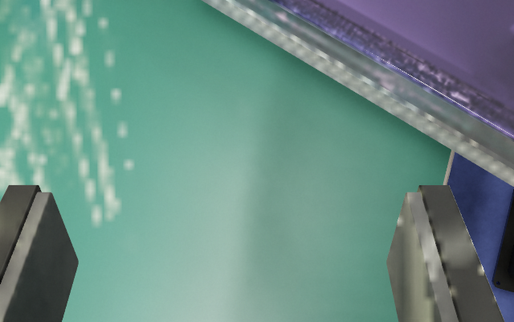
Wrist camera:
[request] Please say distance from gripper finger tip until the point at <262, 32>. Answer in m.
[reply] 0.138 metres
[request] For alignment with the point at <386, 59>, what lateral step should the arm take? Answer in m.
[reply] right: 0.055 metres
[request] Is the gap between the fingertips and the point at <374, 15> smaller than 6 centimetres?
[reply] no
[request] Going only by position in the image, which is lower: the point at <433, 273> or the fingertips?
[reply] the point at <433, 273>
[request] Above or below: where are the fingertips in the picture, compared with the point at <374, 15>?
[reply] below
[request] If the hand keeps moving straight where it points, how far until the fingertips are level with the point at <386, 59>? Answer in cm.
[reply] 9.1 centimetres
